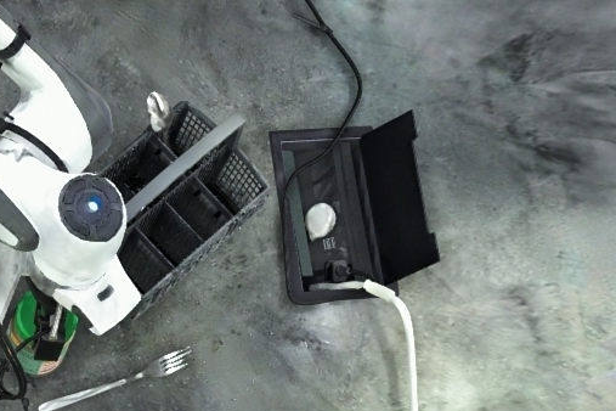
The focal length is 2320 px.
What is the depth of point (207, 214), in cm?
278.5
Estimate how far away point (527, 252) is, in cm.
293.1
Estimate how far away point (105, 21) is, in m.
2.929
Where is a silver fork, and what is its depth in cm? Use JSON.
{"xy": [154, 365], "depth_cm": 279.8}
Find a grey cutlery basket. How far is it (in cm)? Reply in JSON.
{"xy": [192, 237], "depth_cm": 275.4}
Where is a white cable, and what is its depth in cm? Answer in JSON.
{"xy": [380, 293], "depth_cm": 285.2}
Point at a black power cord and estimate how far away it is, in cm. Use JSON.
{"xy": [334, 40], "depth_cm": 296.2}
